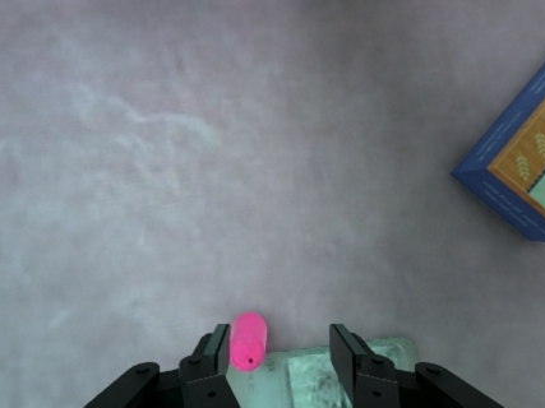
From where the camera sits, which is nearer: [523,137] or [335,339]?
[335,339]

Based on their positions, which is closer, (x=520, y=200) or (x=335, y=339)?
(x=335, y=339)

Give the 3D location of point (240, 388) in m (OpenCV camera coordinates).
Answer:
(-0.029, 0.160, 0.221)

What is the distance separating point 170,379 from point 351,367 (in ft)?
0.25

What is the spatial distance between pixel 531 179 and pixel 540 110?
54 mm

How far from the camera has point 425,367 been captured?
0.10 meters

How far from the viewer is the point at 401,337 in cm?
22.8

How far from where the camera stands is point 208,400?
0.237 ft

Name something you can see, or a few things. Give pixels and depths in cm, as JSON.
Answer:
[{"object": "pink cylinder", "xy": [250, 349], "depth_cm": 18.9}]

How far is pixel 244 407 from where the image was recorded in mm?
220

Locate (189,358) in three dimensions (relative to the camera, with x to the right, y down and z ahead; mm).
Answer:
(-34, 62, 101)

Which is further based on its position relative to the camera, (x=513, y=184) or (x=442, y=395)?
(x=513, y=184)

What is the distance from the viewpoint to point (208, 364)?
0.329 ft

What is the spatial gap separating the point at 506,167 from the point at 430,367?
174mm

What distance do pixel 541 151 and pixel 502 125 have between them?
1.66 inches

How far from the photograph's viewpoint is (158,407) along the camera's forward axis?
0.09 metres

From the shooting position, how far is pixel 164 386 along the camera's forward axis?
9.3 centimetres

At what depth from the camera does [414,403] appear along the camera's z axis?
9.5 centimetres
